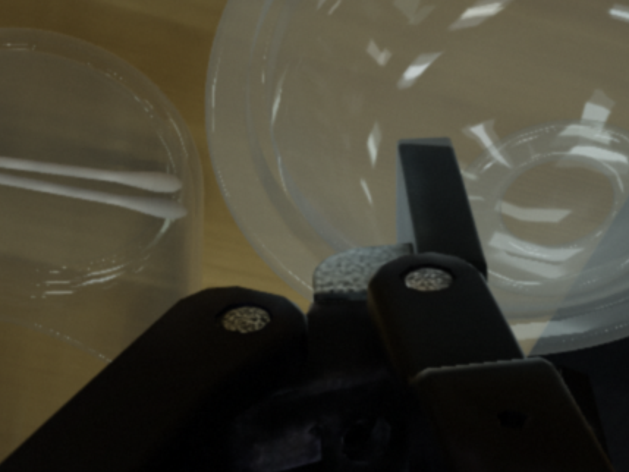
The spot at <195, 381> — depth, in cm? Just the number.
10.8
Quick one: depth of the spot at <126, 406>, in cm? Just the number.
10.5
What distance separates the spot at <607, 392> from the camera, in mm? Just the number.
1462
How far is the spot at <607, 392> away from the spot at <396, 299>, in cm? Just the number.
139.8
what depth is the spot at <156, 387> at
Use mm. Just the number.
107
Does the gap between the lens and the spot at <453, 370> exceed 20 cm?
nope
